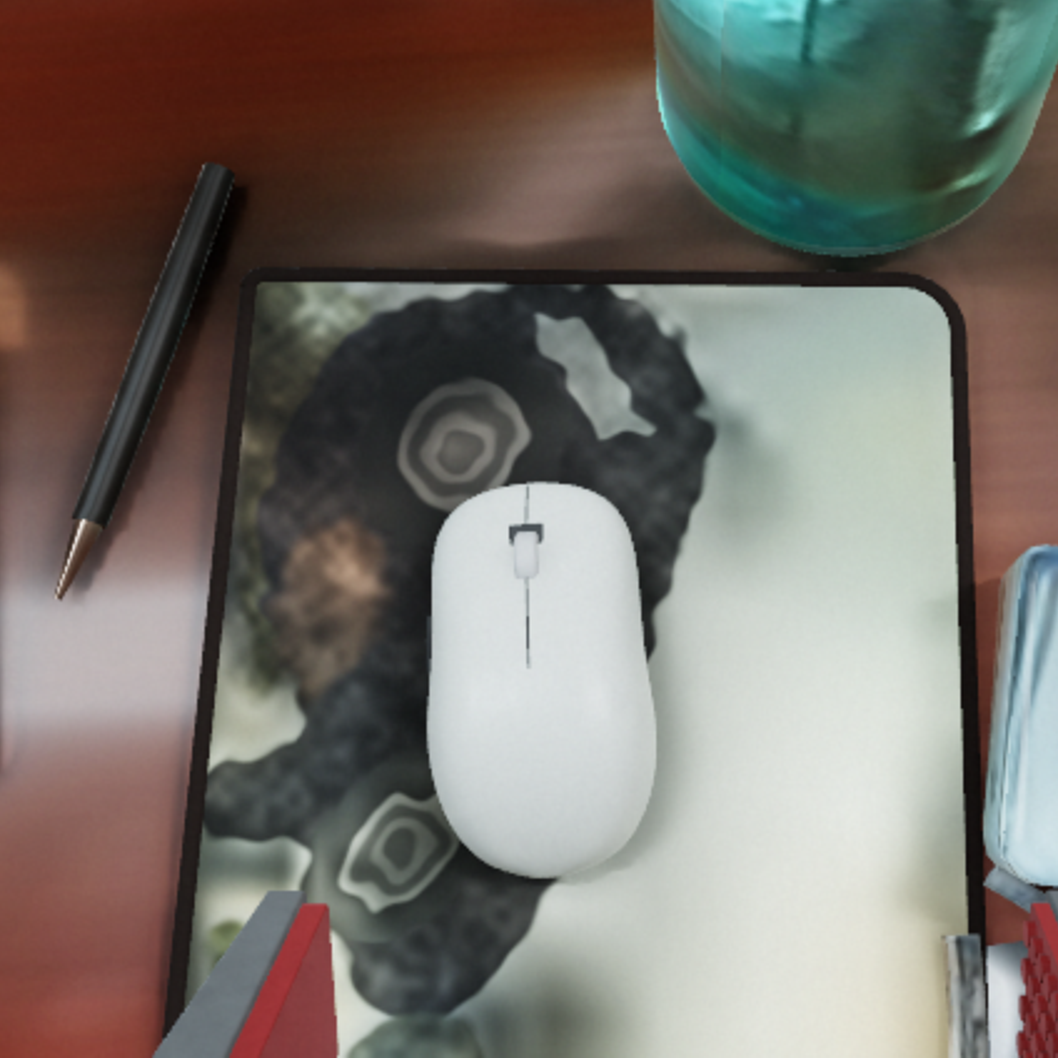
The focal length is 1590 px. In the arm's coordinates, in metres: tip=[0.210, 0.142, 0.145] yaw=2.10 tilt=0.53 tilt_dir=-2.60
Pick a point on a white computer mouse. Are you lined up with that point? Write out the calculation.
White computer mouse: at (525, 662)
Spot straight below the gripper: (693, 929)
Gap right in the image ≈ -0.041 m
Gap up in the image ≈ 0.065 m
Image right, in the arm's axes = (cos(yaw), sin(yaw)) = (cos(2.10), sin(2.10)) = (-0.505, 0.863)
Image up, in the arm's axes = (-sin(yaw), cos(yaw)) = (-0.863, -0.505)
Move = gap right × image right + gap up × image up = -0.041 × (-0.505, 0.863) + 0.065 × (-0.863, -0.505) = (-0.035, -0.068) m
Target = tip + move = (0.210, 0.142) + (-0.035, -0.068) = (0.175, 0.074) m
Distance to move = √((-0.035)² + (-0.068)²) = 0.076 m
Lined up (within 0.02 m)? 0.076 ≥ 0.02, so no
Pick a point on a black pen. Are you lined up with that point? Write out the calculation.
Black pen: at (165, 330)
Spot straight below the gripper: (693, 929)
Gap right in the image ≈ -0.147 m
Gap up in the image ≈ 0.164 m
Image right, in the arm's axes = (cos(yaw), sin(yaw)) = (cos(2.10), sin(2.10)) = (-0.505, 0.863)
Image up, in the arm's axes = (-sin(yaw), cos(yaw)) = (-0.863, -0.505)
Move = gap right × image right + gap up × image up = -0.147 × (-0.505, 0.863) + 0.164 × (-0.863, -0.505) = (-0.067, -0.210) m
Target = tip + move = (0.210, 0.142) + (-0.067, -0.210) = (0.143, -0.068) m
Distance to move = √((-0.067)² + (-0.210)²) = 0.220 m
Lined up (within 0.02 m)? 0.220 ≥ 0.02, so no
